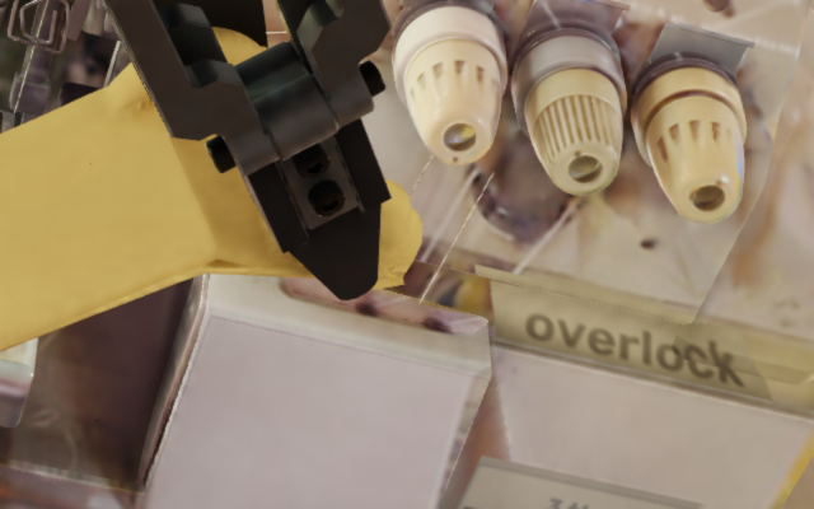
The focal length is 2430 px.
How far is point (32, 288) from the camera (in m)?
0.411
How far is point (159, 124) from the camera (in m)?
0.431
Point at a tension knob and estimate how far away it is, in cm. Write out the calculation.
Location: (567, 68)
Endpoints: (519, 124), (626, 105)
Size in the image = √((626 − 519)² + (124 − 105)²) = 109 px
Physical size ≈ 2.5 cm
Distance from the camera = focal length × physical size / size in the image = 2430 × 2.5 / 109 = 55.7 cm
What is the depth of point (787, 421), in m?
0.626
